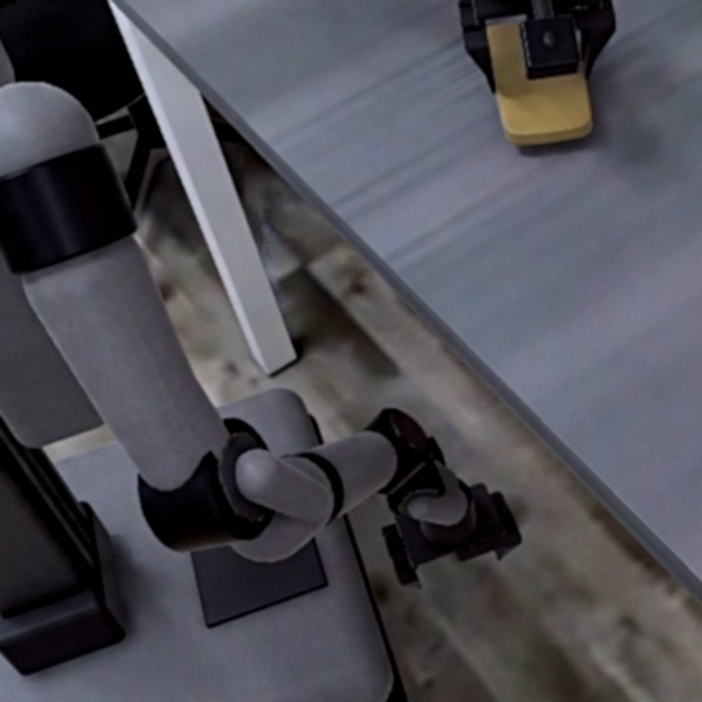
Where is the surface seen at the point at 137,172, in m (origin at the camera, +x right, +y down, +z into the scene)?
(-0.368, -0.311, 2.098)

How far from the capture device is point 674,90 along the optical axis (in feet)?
3.357

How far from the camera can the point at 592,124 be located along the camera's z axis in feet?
3.327

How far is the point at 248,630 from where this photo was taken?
139.9 centimetres

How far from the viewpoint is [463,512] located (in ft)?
3.869

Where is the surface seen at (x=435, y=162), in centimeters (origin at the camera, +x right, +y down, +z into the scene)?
(7.3, -16.2, 101.9)

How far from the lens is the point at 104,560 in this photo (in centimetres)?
143.4

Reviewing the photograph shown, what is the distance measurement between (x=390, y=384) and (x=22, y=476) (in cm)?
74.6

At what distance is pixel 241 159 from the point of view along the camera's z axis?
2246mm

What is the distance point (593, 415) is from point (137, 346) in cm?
31.3

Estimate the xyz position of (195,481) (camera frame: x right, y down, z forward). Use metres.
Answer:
(-0.104, 0.088, 0.819)

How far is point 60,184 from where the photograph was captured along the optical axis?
0.748 metres

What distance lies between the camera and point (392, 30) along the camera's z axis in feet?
3.769

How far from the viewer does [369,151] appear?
1043 mm
